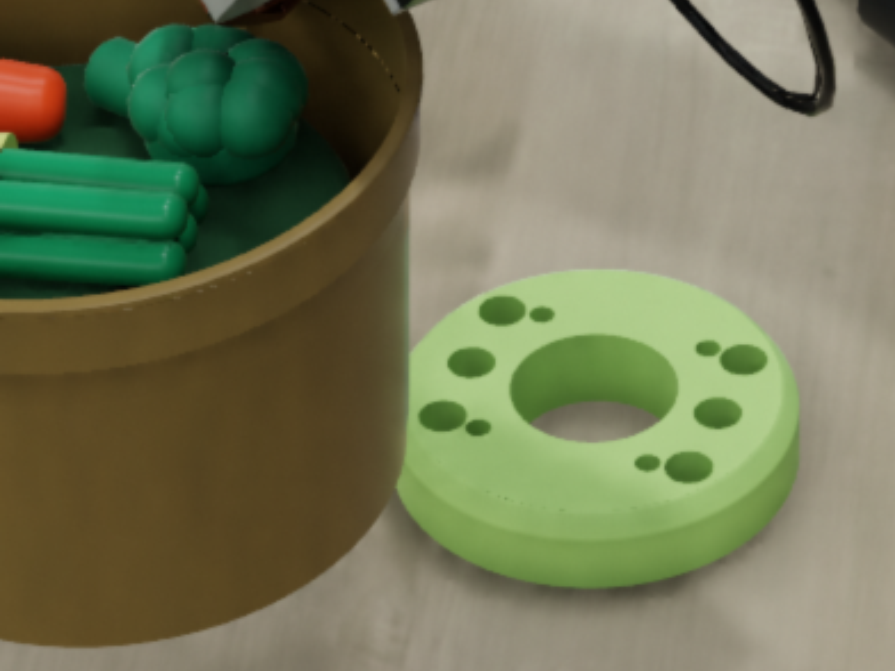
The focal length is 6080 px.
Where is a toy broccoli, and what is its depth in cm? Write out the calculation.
Position in the image: (188, 108)
Opposite edges: (89, 59), (296, 133)
Size in pixels = sqrt((296 - 89)^2 + (133 - 59)^2) = 220 px
Actual size: about 4.5 cm
Depth = focal length * actual size / size in pixels = 6080 * 4.5 / 220 = 124.4 cm
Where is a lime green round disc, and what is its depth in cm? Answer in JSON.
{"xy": [457, 443], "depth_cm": 132.8}
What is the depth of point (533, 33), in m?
1.480
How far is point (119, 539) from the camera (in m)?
1.149
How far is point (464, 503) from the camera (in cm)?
131.8
